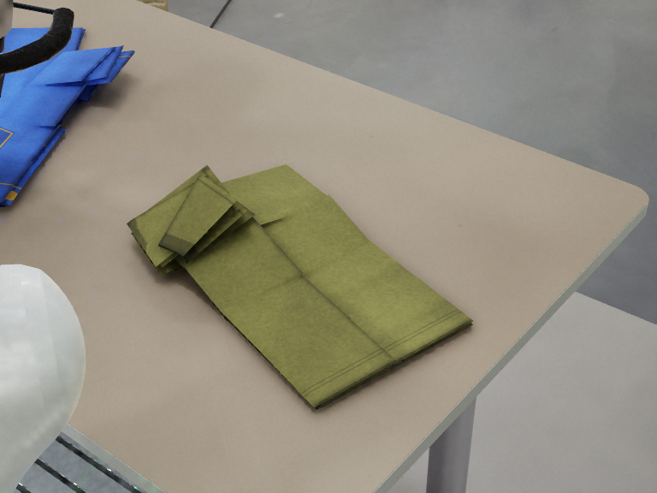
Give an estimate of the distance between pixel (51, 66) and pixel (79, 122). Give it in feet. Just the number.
0.4
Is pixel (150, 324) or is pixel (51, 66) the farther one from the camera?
pixel (51, 66)
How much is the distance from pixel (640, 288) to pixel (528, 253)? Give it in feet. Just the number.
4.7
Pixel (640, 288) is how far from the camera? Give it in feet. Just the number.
7.7
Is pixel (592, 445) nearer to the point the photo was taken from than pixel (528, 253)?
no
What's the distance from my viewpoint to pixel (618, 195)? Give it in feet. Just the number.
3.5
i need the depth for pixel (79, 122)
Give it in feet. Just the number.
4.0
